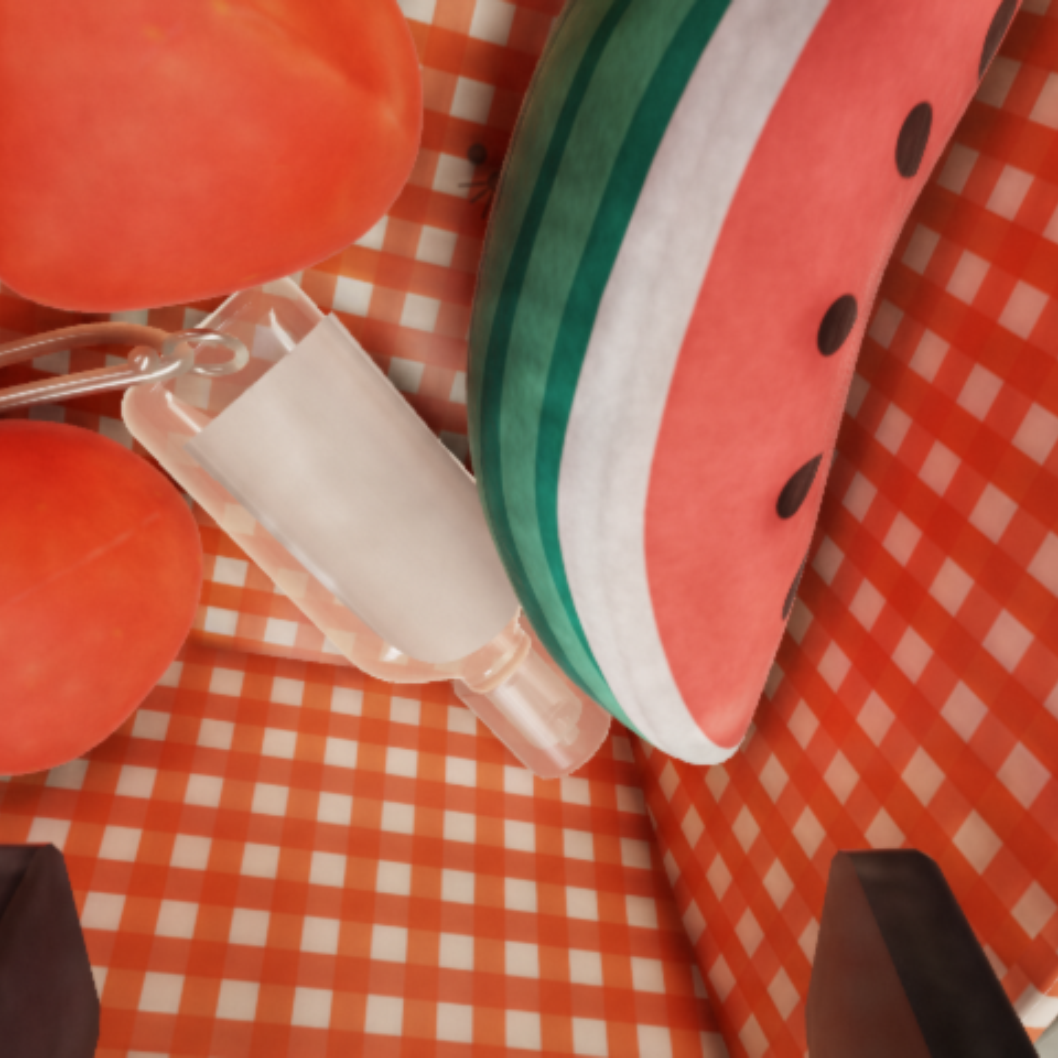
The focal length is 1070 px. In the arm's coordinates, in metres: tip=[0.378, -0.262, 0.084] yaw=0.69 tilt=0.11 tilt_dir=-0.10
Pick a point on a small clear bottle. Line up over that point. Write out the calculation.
Small clear bottle: at (380, 587)
Spot straight below the gripper: (419, 372)
Error right in the picture ≈ -0.007 m
Error up in the picture ≈ -0.026 m
Picture right, in the arm's axes = (cos(yaw), sin(yaw)) = (cos(0.69), sin(0.69)) = (0.771, 0.637)
Picture up, in the arm's axes = (-sin(yaw), cos(yaw)) = (-0.637, 0.771)
Move = error right × picture right + error up × picture up = -0.007 × (0.771, 0.637) + (-0.026) × (-0.637, 0.771) = (0.011, -0.025) m
Goal = tip + move = (0.378, -0.262) + (0.011, -0.025) = (0.389, -0.287) m
Length of the move = √(0.011² + (-0.025)²) = 0.027 m
Lined up to begin with (within 0.02 m)? 0.027 ≥ 0.02, so no
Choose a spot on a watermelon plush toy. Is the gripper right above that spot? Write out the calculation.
Watermelon plush toy: at (686, 148)
Spot straight below the gripper: (419, 372)
Error right in the picture ≈ 0.028 m
Error up in the picture ≈ 0.045 m
Picture right, in the arm's axes = (cos(yaw), sin(yaw)) = (cos(0.69), sin(0.69)) = (0.771, 0.637)
Picture up, in the arm's axes = (-sin(yaw), cos(yaw)) = (-0.637, 0.771)
Move = error right × picture right + error up × picture up = 0.028 × (0.771, 0.637) + 0.045 × (-0.637, 0.771) = (-0.007, 0.053) m
Goal = tip + move = (0.378, -0.262) + (-0.007, 0.053) = (0.371, -0.209) m
Length of the move = √((-0.007)² + 0.053²) = 0.053 m
Lined up (within 0.02 m)? 0.053 ≥ 0.02, so no
